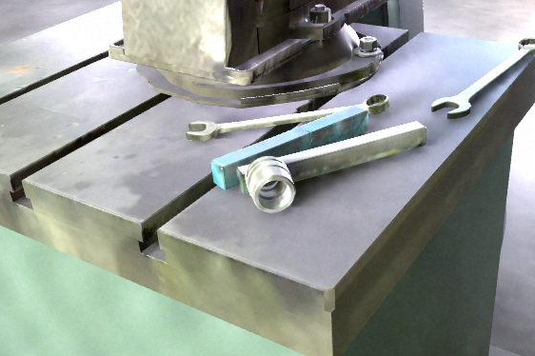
- the silver combination wrench at pixel (460, 102) distance from lens: 758 mm.
- est. distance the silver socket wrench at pixel (306, 168) to the grey machine vise at pixel (172, 37): 245 mm.
